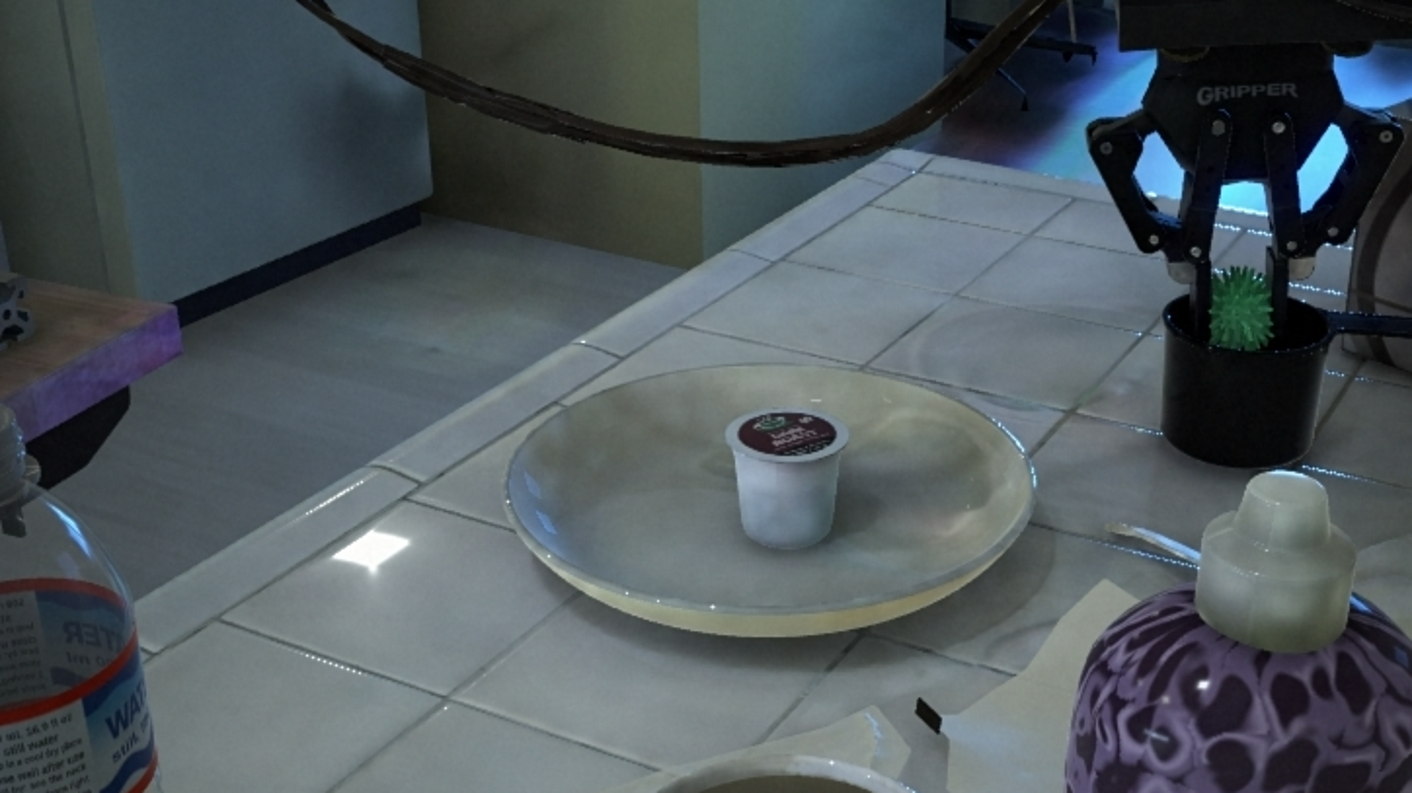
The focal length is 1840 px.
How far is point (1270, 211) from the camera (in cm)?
81.4
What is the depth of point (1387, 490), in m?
0.824
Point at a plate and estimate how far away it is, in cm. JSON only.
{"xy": [627, 532], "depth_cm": 76.3}
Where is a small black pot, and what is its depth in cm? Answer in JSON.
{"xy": [1247, 410], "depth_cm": 82.0}
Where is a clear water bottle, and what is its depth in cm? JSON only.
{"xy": [71, 770], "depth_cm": 43.5}
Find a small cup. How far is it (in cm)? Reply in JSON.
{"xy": [779, 470], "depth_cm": 73.2}
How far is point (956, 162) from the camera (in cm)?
123.6
